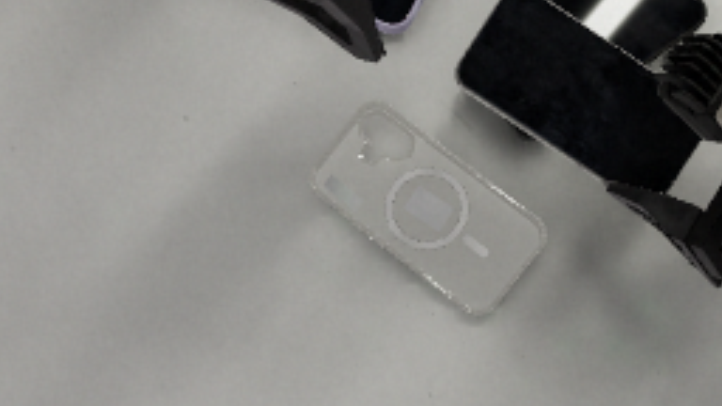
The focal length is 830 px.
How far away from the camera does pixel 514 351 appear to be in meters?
0.525

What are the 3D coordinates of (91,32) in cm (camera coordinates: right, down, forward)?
(-19.0, -11.9, 59.9)

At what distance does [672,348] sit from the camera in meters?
0.517

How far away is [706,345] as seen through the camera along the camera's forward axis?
1.691 ft

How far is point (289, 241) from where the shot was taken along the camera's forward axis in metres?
0.554

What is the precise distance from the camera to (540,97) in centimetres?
49.3

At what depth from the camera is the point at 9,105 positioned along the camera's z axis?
1.944 ft

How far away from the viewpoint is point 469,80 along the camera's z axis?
492 mm

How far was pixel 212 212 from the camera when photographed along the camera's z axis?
563mm

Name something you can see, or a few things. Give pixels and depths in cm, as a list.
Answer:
- clear phone case (458, 212): 54.4 cm
